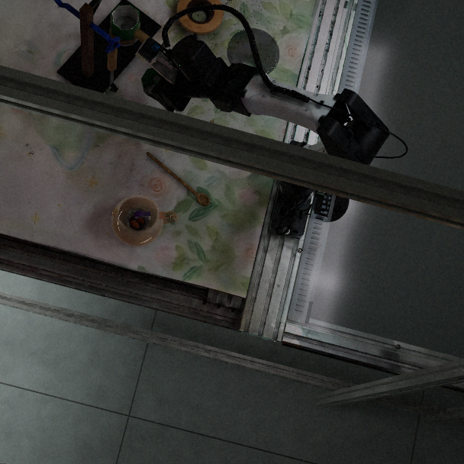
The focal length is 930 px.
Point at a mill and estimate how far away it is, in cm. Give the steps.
Location: (130, 31)
Edge pixels: (126, 4), (131, 44)
Size in pixels = √((131 − 126)² + (44 − 4)²) = 40 px
Real size ≈ 8.7 cm
Depth = focal length × real size / size in pixels = 930 × 8.7 / 40 = 202.3 cm
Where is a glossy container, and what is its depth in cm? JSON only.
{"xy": [157, 214], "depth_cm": 182.6}
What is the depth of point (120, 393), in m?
2.584
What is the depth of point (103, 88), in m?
1.962
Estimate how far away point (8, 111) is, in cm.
193.8
